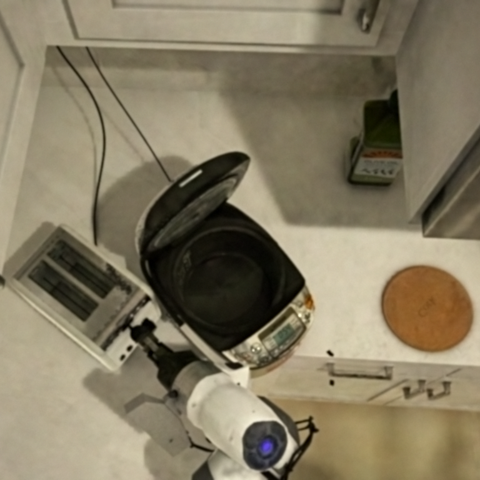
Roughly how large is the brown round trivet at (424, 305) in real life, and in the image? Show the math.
Physical span: about 18.5 cm
Edge pixels: (394, 275), (461, 342)
Span in the image = sqrt((461 - 394)^2 + (342 - 275)^2) = 95 px
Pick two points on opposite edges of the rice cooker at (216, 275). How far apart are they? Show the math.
Physical span: about 25.2 cm
Edge pixels: (160, 302), (280, 246)
Span in the image = sqrt((280 - 160)^2 + (302 - 246)^2) = 132 px
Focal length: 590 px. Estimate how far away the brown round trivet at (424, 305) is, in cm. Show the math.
Depth = focal length * physical span / span in the image = 590 * 18.5 / 95 = 114.9 cm
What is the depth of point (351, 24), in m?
0.797
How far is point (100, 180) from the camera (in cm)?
130.8
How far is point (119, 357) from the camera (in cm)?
113.2
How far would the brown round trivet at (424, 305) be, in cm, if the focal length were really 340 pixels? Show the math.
Depth = focal length * physical span / span in the image = 340 * 18.5 / 95 = 66.2 cm
